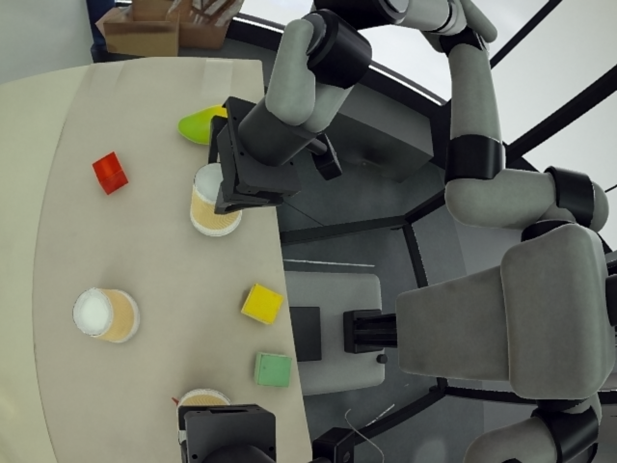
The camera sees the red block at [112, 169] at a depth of 12.7 in.
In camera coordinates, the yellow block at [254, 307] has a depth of 13.0 in.
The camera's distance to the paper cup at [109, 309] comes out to 9.4 in.
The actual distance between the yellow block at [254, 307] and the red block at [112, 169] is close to 10.8 in.
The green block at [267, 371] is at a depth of 12.2 in.
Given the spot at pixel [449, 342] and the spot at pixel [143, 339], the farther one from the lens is the spot at pixel [449, 342].
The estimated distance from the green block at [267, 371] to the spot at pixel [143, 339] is 6.6 in.
